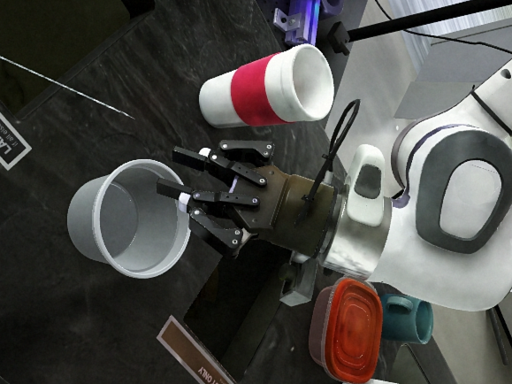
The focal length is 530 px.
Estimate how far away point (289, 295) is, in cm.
56.5
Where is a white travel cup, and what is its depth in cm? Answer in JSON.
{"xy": [286, 88], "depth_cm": 58.3}
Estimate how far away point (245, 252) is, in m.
1.06
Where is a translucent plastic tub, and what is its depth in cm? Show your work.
Pixel: (104, 218)
Endpoints: (108, 175), (158, 275)
Span in pixels = √((158 - 108)² + (275 - 175)²) = 112 px
True span ≈ 11.3 cm
Distance = focal length · true span / span in pixels = 530 · 11.3 / 112 = 53.5 cm
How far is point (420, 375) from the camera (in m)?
1.14
